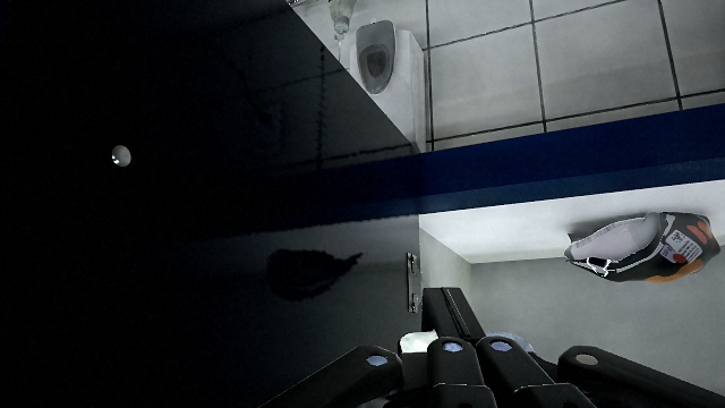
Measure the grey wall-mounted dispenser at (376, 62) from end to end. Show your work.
Actual span ≈ 14.2 cm
Endpoints: (376, 21), (376, 94)
Apparent span = 94 - 21 = 73 px
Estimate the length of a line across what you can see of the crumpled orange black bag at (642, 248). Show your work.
Actual span ≈ 7.1 cm
Endpoints: (642, 217), (642, 282)
Apparent span = 282 - 217 = 65 px
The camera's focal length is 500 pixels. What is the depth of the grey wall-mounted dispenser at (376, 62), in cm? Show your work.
Depth = focal length × actual span / apparent span = 500 × 14.2 / 73 = 97.3 cm
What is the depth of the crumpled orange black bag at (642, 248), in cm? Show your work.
Depth = focal length × actual span / apparent span = 500 × 7.1 / 65 = 54.6 cm
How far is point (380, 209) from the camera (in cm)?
44.7
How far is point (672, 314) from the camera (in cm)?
71.7
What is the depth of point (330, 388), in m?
0.10
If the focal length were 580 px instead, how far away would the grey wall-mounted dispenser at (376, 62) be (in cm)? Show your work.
Depth = focal length × actual span / apparent span = 580 × 14.2 / 73 = 112.8 cm
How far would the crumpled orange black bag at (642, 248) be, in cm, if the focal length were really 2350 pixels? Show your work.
Depth = focal length × actual span / apparent span = 2350 × 7.1 / 65 = 256.7 cm
